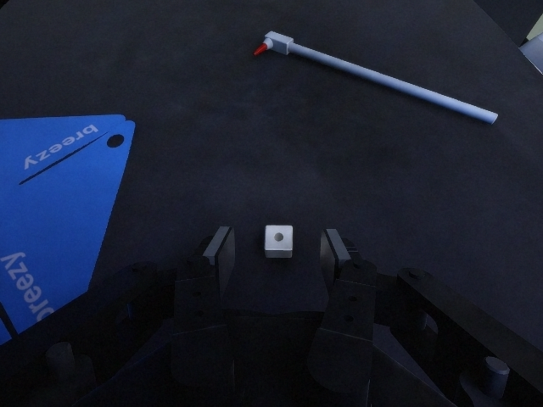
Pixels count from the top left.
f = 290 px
Along the camera's viewing axis, the spot at pixel [335, 326] is 2.8 in out.
Along the camera's viewing axis, the small white block at [271, 246] is 6.7 in out.
Along the camera's viewing axis, the spot at pixel [484, 395] is 2.6 in out.
Along the camera's viewing axis, the white stick at [484, 116] is 9.4 in out.
Along the camera's viewing axis, the spot at pixel [277, 339] is 2.9 in out.
Along the camera's viewing axis, the spot at pixel [104, 248] is 7.3 in out.
